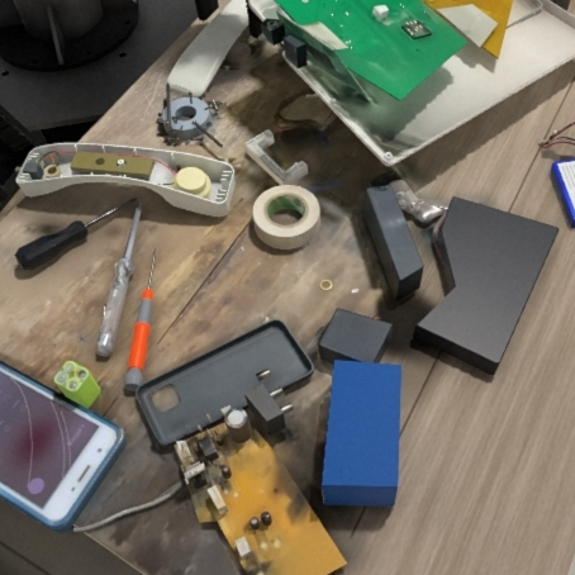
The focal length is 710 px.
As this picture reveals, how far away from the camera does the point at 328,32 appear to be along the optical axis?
575 millimetres

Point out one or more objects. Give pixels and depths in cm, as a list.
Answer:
- green circuit board (350, 12): 63.8 cm
- white handset base shell (209, 193): 66.3 cm
- yellow power board (223, 456): 52.3 cm
- blue cardboard box (350, 440): 48.6 cm
- black angular block (486, 304): 56.7 cm

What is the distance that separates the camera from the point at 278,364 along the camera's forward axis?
0.570 meters

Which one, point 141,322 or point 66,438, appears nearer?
point 66,438

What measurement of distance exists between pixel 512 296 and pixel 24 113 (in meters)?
0.795

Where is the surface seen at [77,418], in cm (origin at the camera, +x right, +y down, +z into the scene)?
(-16.3, 10.2, 54.3)

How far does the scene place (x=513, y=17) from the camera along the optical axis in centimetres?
71.9

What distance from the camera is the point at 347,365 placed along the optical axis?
1.698 feet

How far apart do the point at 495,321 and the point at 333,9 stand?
0.311 meters

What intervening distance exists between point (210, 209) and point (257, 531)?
0.960 ft

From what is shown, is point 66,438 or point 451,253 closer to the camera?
point 66,438

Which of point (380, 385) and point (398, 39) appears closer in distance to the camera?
point (380, 385)

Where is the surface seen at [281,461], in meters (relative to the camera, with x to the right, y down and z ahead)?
(-0.004, 0.128, 0.518)

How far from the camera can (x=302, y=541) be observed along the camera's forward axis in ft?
1.594

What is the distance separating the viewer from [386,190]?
0.624m

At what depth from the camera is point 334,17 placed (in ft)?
2.071

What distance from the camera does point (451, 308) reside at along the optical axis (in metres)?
0.567

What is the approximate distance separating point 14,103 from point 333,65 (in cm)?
67.3
